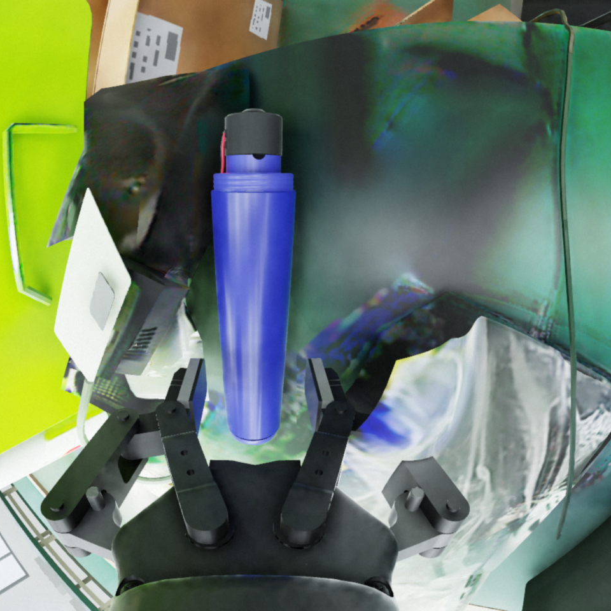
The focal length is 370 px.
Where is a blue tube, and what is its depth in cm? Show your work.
Pixel: (256, 294)
Edge pixels: (216, 287), (290, 291)
Size in pixels = √((290 − 216)² + (291 − 287)²) = 74 px
Real size ≈ 3.6 cm
Distance = focal length × real size / size in pixels = 370 × 3.6 / 74 = 18.0 cm
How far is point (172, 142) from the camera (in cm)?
16.1
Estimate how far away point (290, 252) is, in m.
0.17
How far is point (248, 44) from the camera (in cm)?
76.8
